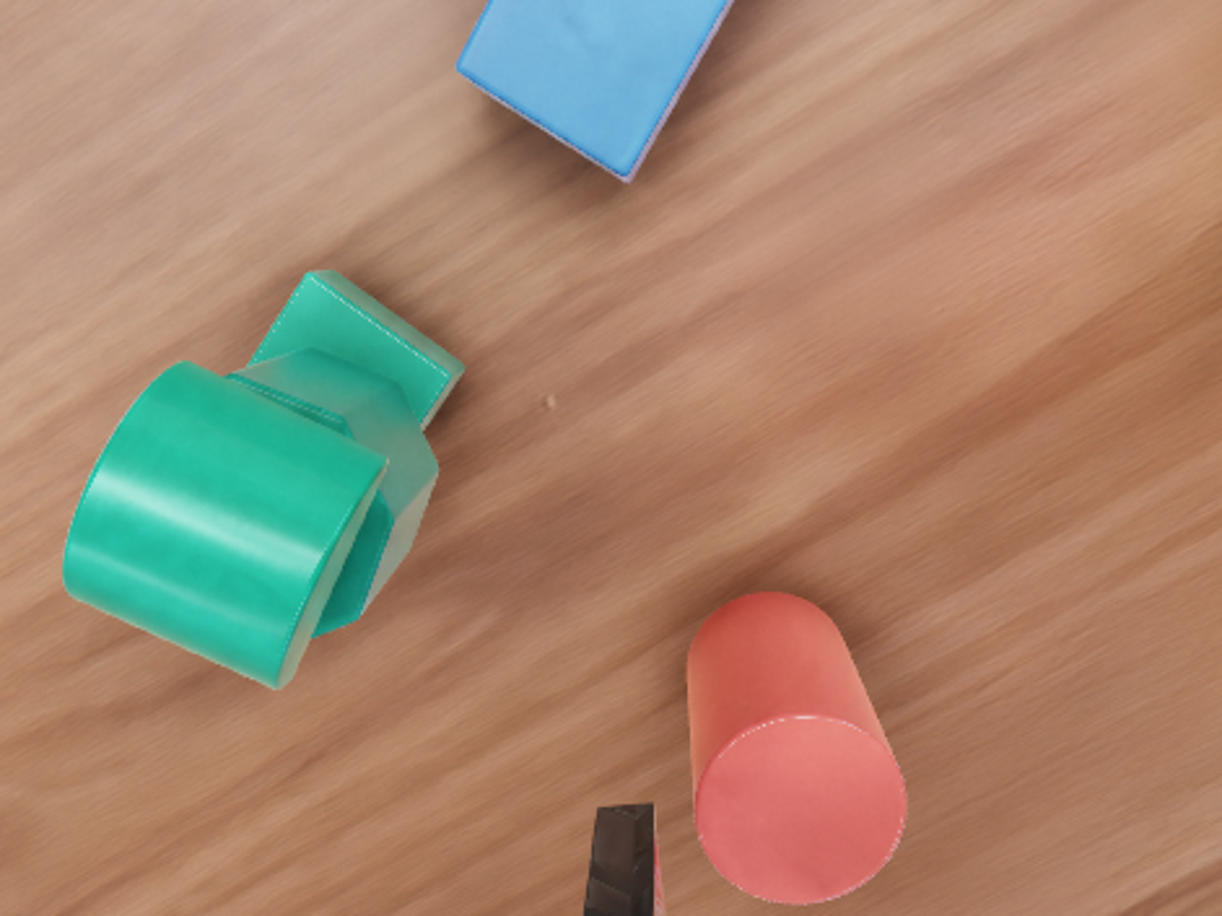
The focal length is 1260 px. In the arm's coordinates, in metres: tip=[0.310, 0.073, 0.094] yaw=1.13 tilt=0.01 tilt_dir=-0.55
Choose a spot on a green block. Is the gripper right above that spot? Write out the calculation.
Green block: pixel (385, 346)
Where the gripper would land: (855, 650)
Offset right in the image ~ -0.078 m
Offset up in the image ~ 0.062 m
Image right, in the arm's axes = (cos(yaw), sin(yaw)) = (cos(1.13), sin(1.13)) = (0.427, 0.904)
Image up, in the arm's axes = (-sin(yaw), cos(yaw)) = (-0.904, 0.427)
Move = offset right * image right + offset up * image up = -0.078 * (0.427, 0.904) + 0.062 * (-0.904, 0.427) = (-0.089, -0.044) m
Target = tip + move = (0.310, 0.073) + (-0.089, -0.044) = (0.221, 0.029) m
Distance to move = sqrt((-0.089)**2 + (-0.044)**2) = 0.099 m
Lined up (within 0.02 m)? 0.099 >= 0.02, so no
